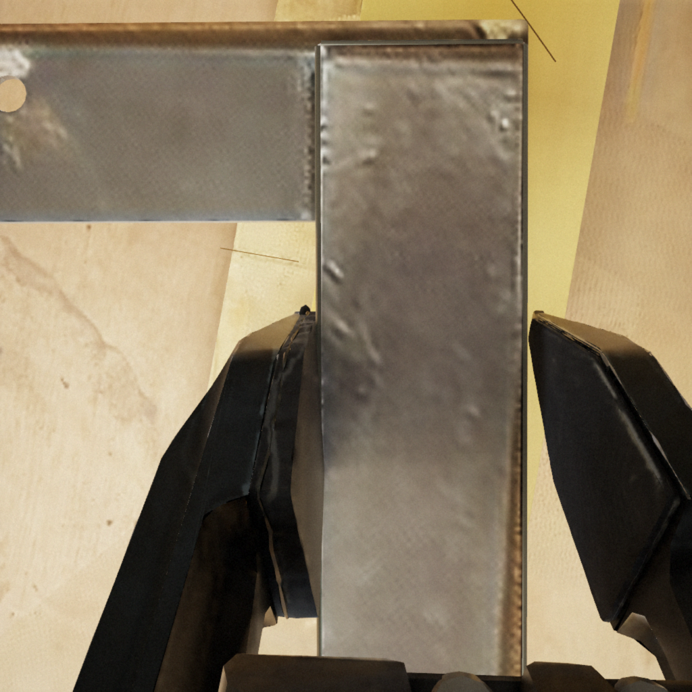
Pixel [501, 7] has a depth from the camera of 14 centimetres.
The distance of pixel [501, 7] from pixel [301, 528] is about 14 centimetres.
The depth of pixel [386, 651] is 9 centimetres.
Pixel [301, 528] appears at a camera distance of 6 centimetres.
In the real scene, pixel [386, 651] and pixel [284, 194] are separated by 8 centimetres, point to point.
